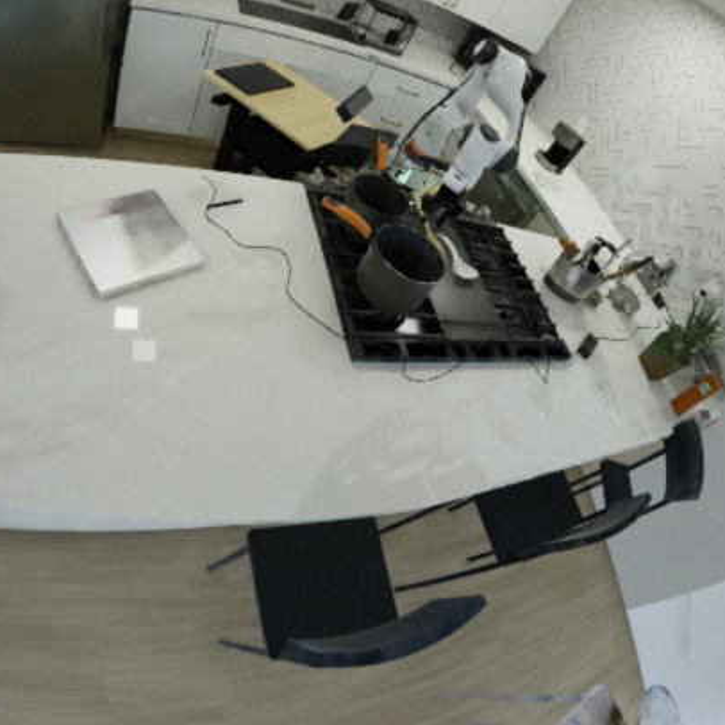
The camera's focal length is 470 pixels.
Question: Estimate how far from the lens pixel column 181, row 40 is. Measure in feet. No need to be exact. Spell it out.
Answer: Six feet

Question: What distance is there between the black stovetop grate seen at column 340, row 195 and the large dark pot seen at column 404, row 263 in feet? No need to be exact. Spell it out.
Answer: One foot

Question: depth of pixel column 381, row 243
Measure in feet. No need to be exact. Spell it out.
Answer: Four feet

